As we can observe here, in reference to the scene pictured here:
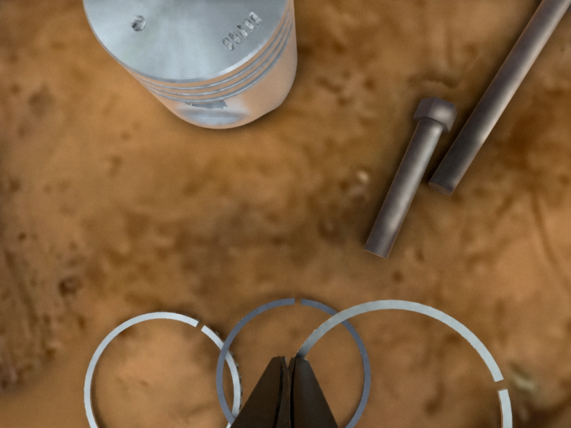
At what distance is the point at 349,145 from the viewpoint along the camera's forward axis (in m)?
0.14

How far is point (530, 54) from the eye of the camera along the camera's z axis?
12.7cm

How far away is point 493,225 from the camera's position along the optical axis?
13.4 cm

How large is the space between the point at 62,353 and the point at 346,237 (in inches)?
4.34

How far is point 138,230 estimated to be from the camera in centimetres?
14.2

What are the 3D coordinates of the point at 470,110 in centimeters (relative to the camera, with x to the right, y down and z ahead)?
(6.5, -3.6, 13.7)

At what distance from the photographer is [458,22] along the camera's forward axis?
0.14 meters

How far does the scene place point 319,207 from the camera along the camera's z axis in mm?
138

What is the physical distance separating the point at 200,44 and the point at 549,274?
13.2 cm

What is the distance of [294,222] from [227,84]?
0.06m

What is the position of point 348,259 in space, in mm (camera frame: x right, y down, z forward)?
(22, 16, 137)

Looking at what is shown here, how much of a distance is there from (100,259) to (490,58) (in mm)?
158

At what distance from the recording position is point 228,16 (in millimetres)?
95

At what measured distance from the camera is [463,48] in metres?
0.14
